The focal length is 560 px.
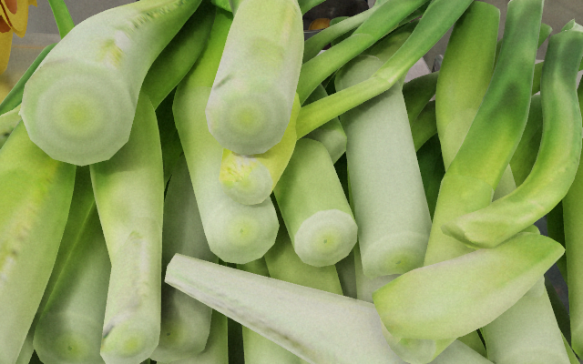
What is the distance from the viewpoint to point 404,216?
0.183 metres

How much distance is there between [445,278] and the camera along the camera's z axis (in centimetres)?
14.5

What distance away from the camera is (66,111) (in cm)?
16.0

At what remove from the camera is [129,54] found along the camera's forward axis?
0.592 feet

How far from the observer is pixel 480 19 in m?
0.277

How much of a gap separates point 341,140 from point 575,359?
11.1cm

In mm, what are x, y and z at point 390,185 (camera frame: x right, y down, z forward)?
(34, 1, 191)

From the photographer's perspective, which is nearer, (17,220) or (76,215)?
(17,220)

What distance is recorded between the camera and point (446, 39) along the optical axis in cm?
136.8

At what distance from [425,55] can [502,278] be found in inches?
51.86

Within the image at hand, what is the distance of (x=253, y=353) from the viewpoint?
0.189 metres

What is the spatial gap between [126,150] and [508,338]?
13.8 centimetres

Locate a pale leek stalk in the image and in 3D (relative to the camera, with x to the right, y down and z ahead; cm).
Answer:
[334, 319], at (1.3, 4.1, 16.5)

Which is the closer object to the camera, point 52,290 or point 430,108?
point 52,290

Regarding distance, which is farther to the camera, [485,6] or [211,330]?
[485,6]

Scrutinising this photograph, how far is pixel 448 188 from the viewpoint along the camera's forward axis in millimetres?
188

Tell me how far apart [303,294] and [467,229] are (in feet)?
0.171

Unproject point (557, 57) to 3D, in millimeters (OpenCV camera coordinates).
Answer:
(131, -61, 276)
